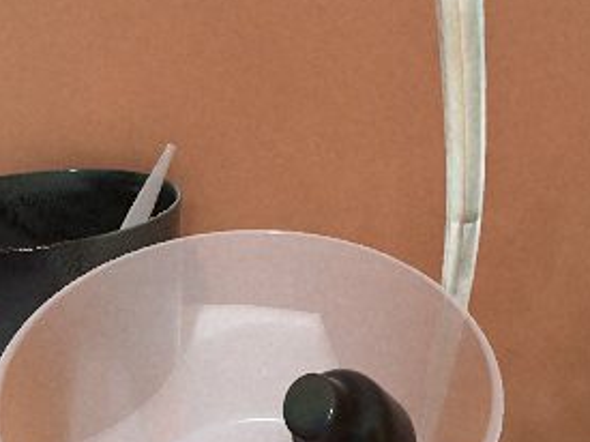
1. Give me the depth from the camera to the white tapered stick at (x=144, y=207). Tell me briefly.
0.123 m or so.
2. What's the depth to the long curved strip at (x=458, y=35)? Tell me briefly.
I'd say 0.045 m.
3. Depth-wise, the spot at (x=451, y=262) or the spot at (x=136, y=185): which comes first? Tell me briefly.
It's the spot at (x=451, y=262).
